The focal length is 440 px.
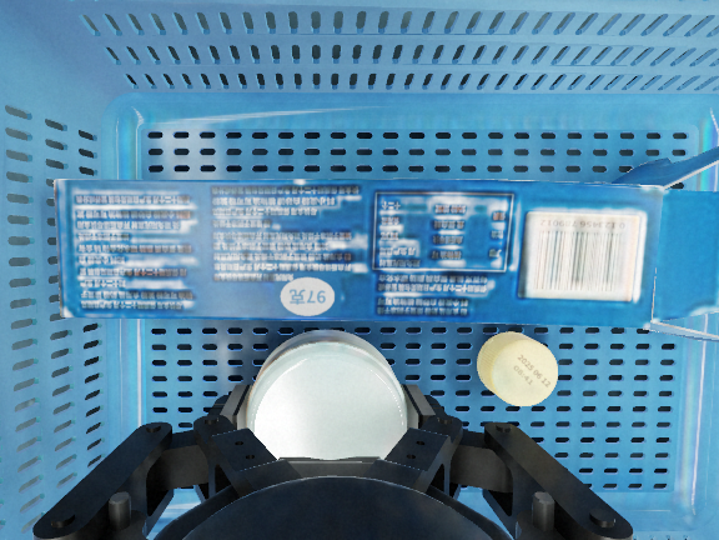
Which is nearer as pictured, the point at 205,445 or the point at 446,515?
the point at 446,515

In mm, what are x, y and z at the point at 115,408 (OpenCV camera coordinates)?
(-114, 64, 195)

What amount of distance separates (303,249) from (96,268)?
0.073 meters

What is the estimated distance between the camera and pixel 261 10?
5.63 inches

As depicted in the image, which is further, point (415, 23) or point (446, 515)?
point (415, 23)

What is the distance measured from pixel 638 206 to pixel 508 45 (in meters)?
0.074

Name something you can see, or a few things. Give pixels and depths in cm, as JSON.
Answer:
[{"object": "blue cookie box", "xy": [659, 244], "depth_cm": 16.4}]

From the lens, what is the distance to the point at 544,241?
0.522 ft

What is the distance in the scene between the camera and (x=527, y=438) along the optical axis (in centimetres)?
14.9

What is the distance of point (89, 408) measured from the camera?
0.588ft

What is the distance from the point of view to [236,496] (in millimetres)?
110

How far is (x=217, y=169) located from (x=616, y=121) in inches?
7.23

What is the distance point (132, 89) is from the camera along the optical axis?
7.12 inches

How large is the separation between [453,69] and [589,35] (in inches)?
1.84

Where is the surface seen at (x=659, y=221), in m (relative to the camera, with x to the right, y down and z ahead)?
(0.103, -0.017, 0.163)

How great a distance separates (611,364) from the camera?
0.226m

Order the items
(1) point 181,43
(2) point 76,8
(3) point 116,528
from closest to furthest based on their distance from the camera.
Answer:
(3) point 116,528
(2) point 76,8
(1) point 181,43

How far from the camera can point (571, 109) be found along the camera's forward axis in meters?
0.209
